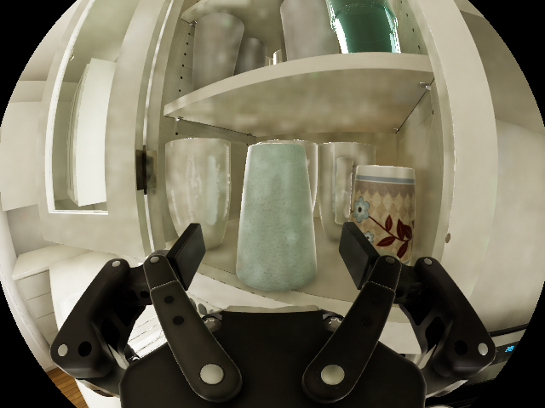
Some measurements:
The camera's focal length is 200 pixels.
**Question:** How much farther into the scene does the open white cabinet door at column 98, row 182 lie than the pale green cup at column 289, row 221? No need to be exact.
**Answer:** around 4cm

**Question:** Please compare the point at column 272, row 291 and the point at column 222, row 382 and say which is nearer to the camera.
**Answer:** the point at column 222, row 382

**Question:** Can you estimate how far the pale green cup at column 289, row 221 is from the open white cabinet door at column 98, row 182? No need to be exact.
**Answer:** around 27cm

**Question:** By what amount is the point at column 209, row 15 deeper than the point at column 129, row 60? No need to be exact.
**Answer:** around 4cm

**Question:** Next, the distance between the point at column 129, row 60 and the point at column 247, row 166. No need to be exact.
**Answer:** around 24cm

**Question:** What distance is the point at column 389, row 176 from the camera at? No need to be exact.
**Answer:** around 16cm

